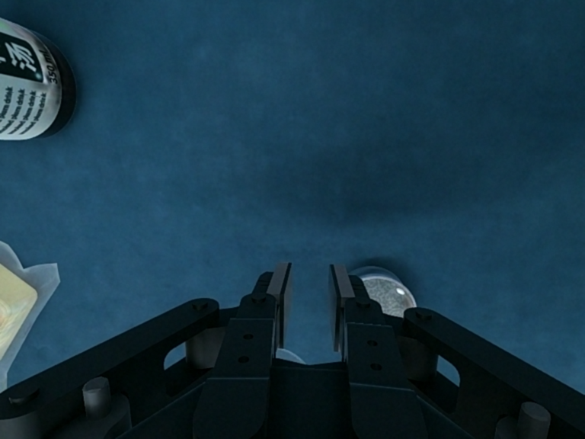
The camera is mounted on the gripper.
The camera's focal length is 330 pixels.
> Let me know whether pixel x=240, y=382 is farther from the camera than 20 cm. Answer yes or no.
No.
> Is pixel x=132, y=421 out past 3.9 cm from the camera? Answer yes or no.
Yes.
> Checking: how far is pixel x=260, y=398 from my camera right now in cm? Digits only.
6.0
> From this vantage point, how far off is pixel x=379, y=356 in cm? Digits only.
7.6
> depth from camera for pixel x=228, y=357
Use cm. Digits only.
7.5
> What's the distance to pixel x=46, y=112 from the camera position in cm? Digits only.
19.0
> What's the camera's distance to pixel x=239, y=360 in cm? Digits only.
7.5
